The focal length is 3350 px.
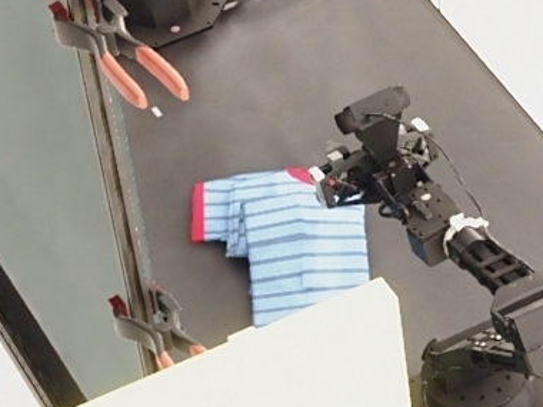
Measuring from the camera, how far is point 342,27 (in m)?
4.559

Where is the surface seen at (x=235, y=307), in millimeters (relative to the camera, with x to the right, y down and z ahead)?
(-45, 130, 4188)

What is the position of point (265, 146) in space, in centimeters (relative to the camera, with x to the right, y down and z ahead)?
(-0.8, -7.5, 440.2)

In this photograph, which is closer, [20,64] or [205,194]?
[20,64]

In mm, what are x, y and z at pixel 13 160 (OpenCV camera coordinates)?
(-294, -49, 3819)

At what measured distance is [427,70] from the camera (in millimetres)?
4475

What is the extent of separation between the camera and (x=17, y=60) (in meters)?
3.588

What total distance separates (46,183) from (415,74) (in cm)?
90.1

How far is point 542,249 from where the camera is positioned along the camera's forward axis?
4.203m

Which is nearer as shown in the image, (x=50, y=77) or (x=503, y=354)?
(x=50, y=77)

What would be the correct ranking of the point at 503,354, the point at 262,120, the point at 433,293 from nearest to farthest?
the point at 503,354, the point at 433,293, the point at 262,120

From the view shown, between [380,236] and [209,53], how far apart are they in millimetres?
445

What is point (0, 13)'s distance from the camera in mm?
3576

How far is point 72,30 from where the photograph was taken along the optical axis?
310.7 centimetres

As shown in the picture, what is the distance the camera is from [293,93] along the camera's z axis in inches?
176.09

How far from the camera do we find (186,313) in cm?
419.0

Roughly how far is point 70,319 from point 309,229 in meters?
0.464

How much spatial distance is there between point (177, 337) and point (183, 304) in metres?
0.851

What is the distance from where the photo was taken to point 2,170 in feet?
12.810

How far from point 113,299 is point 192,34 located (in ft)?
3.829

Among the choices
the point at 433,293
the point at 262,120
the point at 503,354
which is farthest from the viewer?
the point at 262,120

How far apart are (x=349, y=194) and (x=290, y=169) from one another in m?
0.401
